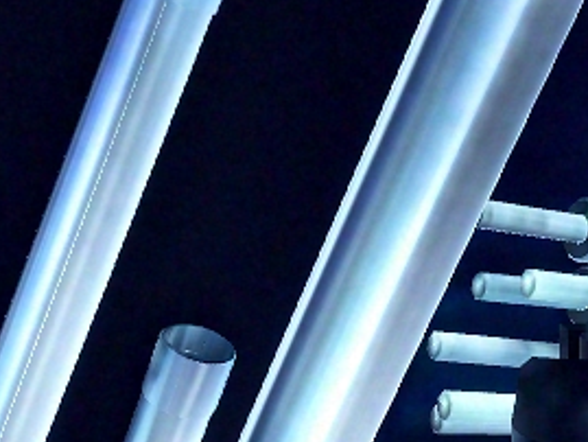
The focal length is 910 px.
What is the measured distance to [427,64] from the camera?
9.6 cm

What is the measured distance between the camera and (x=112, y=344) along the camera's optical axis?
0.201m

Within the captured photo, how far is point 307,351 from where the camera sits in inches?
4.23

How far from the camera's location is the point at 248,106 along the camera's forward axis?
18.7cm

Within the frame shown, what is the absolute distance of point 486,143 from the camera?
9.7 centimetres

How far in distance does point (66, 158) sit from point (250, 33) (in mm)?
43

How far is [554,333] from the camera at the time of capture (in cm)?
23.4

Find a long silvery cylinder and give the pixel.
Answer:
(372, 243)

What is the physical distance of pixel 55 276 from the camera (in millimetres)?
175

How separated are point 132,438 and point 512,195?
0.102m

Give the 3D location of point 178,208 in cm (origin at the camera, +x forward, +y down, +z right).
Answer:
(19.2, -0.3, -2.4)

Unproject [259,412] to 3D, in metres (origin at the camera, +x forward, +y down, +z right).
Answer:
(0.114, 0.024, -0.004)

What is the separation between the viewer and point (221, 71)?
18.2cm
